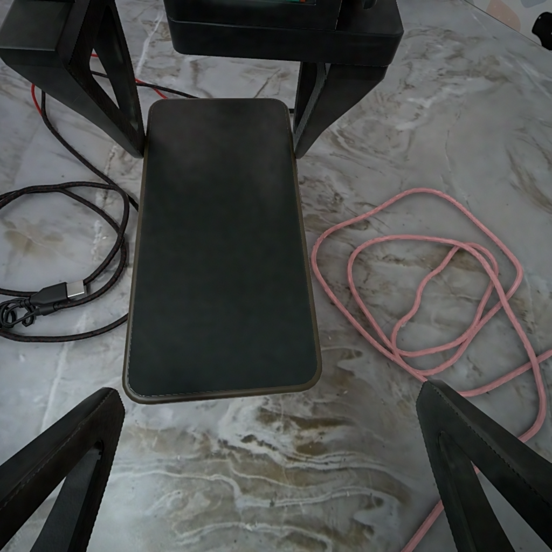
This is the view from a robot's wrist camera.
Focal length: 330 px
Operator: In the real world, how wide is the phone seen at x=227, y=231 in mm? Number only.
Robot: 76
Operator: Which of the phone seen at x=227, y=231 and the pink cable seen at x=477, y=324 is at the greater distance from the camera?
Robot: pink cable
